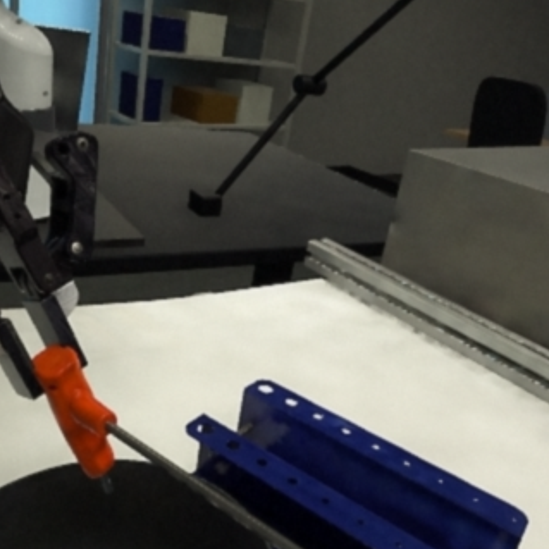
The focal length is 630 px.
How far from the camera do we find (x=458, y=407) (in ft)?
2.064

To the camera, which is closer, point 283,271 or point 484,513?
point 484,513

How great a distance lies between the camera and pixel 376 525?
0.339 m

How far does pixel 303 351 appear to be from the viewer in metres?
0.678

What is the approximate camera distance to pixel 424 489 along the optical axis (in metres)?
0.379

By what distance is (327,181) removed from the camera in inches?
55.10

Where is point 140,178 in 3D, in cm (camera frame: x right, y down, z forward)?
(-25.6, -18.3, 116.7)

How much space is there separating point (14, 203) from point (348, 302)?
61.5 cm

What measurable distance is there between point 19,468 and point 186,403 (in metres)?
0.156

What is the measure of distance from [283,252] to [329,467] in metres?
0.554

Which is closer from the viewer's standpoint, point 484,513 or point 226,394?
point 484,513

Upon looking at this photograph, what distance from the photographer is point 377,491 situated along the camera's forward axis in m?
0.398

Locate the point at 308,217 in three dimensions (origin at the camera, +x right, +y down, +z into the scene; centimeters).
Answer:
(5.9, -10.1, 111.1)

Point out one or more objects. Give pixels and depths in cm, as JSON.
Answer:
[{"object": "orange handled wrench", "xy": [88, 448], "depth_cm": 28.3}]

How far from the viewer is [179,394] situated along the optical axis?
1.840 ft

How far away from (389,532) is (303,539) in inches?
2.64

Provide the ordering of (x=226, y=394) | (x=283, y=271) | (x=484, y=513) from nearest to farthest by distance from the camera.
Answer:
(x=484, y=513), (x=226, y=394), (x=283, y=271)

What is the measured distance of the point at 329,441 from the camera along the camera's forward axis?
0.409m
